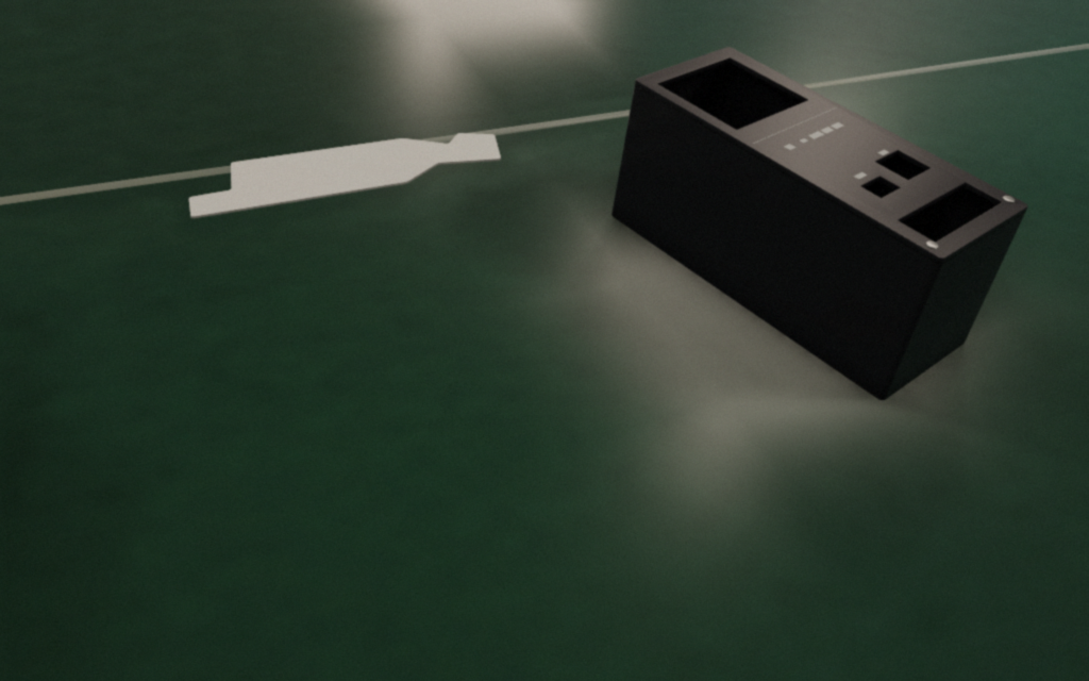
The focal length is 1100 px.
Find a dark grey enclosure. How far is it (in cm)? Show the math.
Pixel: (756, 166)
Edge pixels: (626, 128), (977, 314)
Apparent size = sqrt((977 - 626)**2 + (314 - 128)**2) = 397 px
Real size ~ 10.3 cm
Depth = focal length * real size / apparent size = 1100 * 10.3 / 397 = 28.5 cm
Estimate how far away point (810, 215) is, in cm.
26.4
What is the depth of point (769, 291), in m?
0.284
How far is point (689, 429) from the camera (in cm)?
25.6
